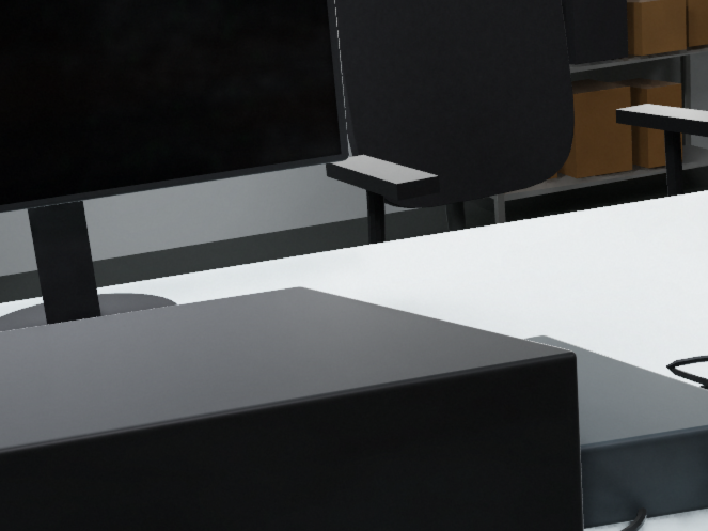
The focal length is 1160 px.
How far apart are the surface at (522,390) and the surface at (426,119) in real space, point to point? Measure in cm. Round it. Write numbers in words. One hundred fifty-three centimetres
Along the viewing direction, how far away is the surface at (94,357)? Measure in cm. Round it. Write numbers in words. Sixty-six centimetres
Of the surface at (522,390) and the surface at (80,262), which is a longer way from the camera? The surface at (80,262)
